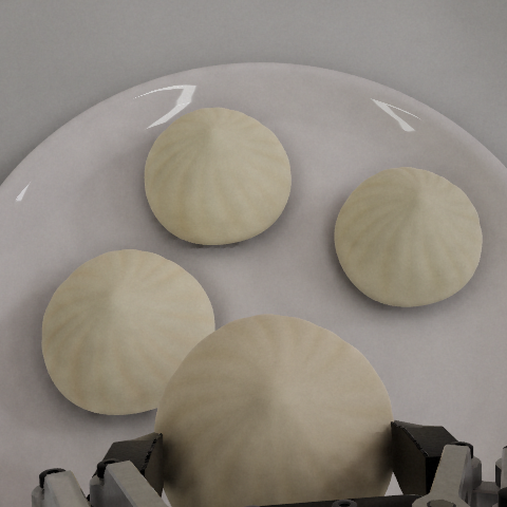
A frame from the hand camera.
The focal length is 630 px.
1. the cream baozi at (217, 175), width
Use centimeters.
~8.0 cm.
